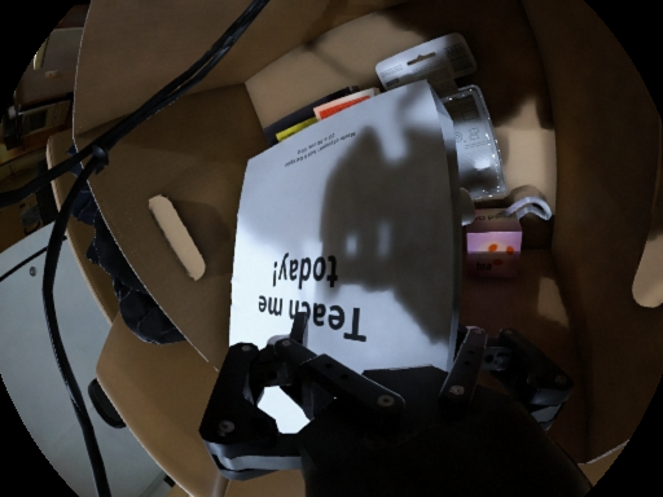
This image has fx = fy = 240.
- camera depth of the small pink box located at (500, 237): 20.6 cm
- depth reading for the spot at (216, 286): 27.1 cm
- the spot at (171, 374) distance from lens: 30.5 cm
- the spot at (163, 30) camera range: 8.8 cm
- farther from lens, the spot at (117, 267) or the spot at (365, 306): the spot at (117, 267)
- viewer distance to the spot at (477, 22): 13.4 cm
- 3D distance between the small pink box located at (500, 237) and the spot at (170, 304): 35.1 cm
